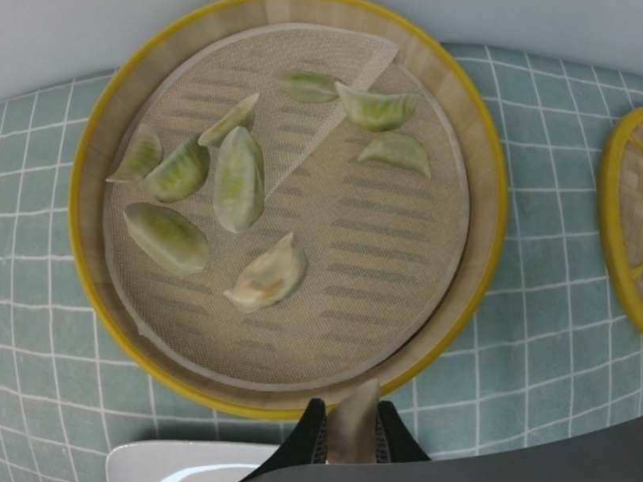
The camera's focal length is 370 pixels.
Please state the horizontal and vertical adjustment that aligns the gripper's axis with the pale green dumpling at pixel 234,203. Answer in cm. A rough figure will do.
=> left by 7 centimeters / up by 7 centimeters
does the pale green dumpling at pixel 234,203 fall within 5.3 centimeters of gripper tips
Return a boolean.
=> false
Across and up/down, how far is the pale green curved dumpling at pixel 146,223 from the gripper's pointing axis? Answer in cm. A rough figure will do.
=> left by 12 centimeters / up by 6 centimeters
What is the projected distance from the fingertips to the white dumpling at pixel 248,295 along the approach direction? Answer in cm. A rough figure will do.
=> about 6 centimeters
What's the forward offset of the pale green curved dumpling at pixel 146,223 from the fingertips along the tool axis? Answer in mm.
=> about 70 millimeters
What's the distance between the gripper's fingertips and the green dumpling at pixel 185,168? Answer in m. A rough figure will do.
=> about 0.16 meters
